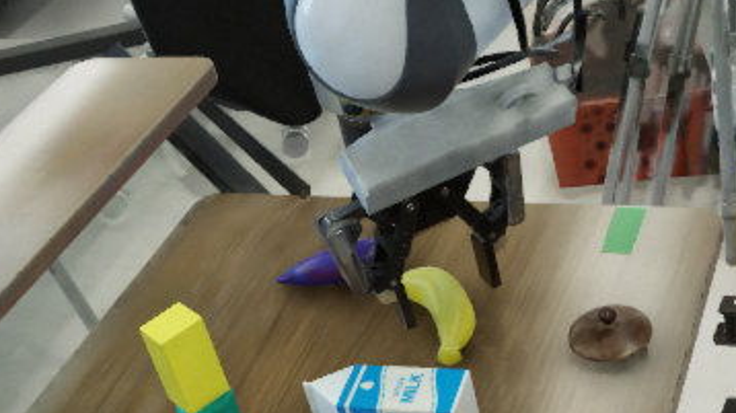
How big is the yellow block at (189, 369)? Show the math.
Real size ≈ 6.6 cm
Opposite edges: (164, 310), (205, 404)
Size in the image = sqrt((205 - 164)^2 + (404 - 310)^2) = 103 px
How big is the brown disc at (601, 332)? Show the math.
Real size ≈ 5.4 cm
Opposite edges: (569, 332), (653, 332)
Size in the image = 653 - 569 = 84 px
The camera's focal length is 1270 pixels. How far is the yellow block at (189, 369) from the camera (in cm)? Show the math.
Depth = focal length * real size / size in the image = 1270 * 6.6 / 103 = 81.4 cm
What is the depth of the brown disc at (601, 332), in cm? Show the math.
Depth = focal length * real size / size in the image = 1270 * 5.4 / 84 = 81.6 cm
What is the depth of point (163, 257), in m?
1.040
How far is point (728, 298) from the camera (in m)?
0.754
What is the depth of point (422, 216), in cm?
83.0
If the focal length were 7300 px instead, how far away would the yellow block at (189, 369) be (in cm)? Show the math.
Depth = focal length * real size / size in the image = 7300 * 6.6 / 103 = 467.8 cm
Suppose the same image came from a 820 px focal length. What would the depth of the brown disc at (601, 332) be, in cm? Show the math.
Depth = focal length * real size / size in the image = 820 * 5.4 / 84 = 52.7 cm
